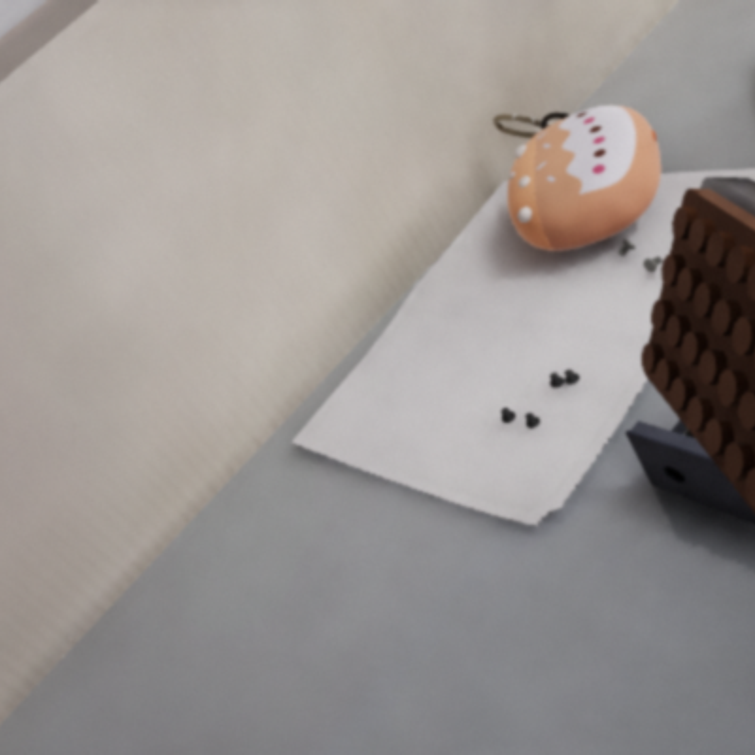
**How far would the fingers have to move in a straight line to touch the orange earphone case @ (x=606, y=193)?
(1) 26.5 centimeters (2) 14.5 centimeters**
1

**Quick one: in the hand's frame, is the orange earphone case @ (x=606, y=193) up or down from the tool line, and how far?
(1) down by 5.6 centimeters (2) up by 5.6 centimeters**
1

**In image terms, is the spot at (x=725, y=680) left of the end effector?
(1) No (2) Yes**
1

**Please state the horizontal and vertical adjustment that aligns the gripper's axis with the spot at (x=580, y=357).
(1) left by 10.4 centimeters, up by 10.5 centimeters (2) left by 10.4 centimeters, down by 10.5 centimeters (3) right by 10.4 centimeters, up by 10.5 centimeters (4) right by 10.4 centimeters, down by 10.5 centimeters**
4

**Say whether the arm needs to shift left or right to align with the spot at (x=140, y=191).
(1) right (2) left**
2

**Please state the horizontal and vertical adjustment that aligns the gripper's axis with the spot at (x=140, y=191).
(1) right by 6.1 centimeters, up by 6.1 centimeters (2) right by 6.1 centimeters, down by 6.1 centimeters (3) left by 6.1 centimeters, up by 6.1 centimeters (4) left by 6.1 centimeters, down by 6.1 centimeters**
4

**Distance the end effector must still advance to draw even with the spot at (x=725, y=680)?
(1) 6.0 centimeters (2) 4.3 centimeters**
1

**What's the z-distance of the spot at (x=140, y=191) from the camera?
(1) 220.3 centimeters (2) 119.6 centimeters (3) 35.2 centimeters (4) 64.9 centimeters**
3

